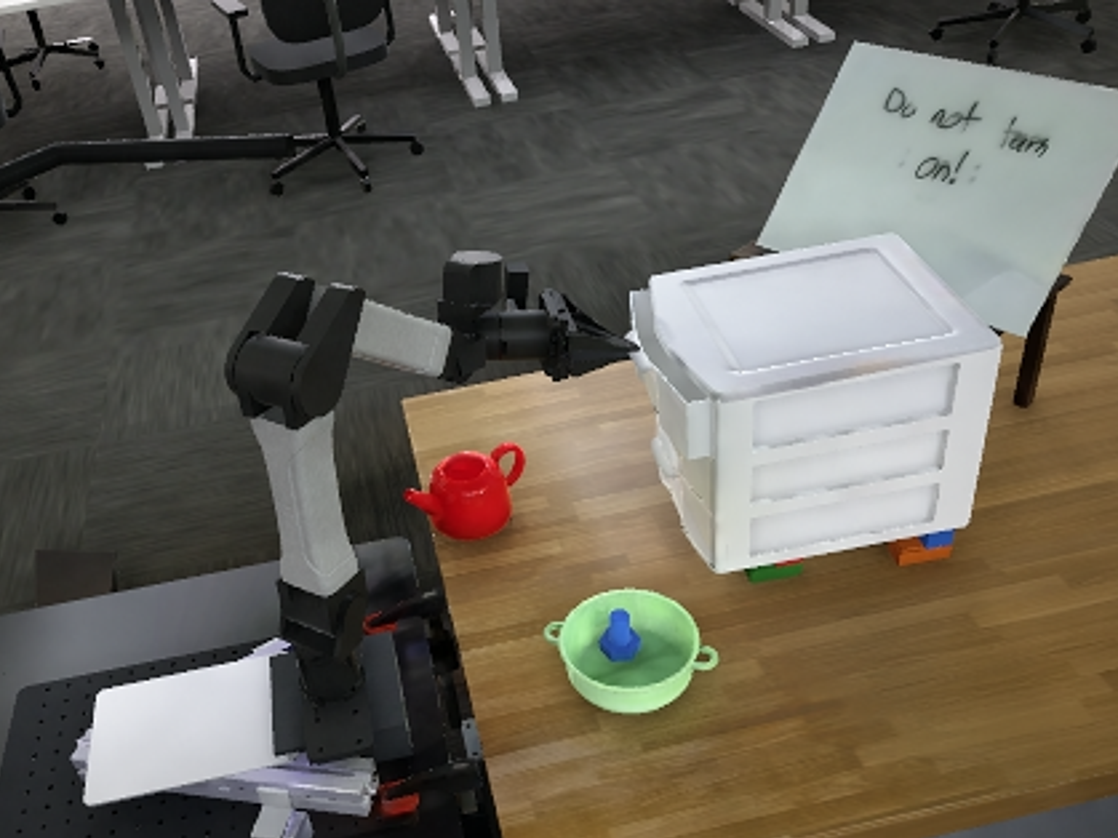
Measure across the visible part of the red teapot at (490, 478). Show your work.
Physical size: about 15.7 cm
Edges: (435, 526), (522, 451)
Apparent size = sqrt((522 - 435)^2 + (526 - 451)^2) = 115 px
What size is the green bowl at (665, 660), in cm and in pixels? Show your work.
Physical size: about 15.7 cm
Edges: (573, 687), (688, 611)
Apparent size = sqrt((688 - 573)^2 + (687 - 611)^2) = 138 px
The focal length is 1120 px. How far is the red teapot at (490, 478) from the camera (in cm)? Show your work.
Depth = focal length * physical size / apparent size = 1120 * 15.7 / 115 = 152.9 cm
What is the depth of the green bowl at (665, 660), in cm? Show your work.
Depth = focal length * physical size / apparent size = 1120 * 15.7 / 138 = 127.4 cm
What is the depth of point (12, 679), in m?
1.386
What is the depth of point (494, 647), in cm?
133.8
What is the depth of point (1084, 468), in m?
1.452
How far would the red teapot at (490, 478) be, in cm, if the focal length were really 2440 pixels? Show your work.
Depth = focal length * physical size / apparent size = 2440 * 15.7 / 115 = 333.1 cm
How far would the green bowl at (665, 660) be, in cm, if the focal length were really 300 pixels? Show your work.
Depth = focal length * physical size / apparent size = 300 * 15.7 / 138 = 34.1 cm
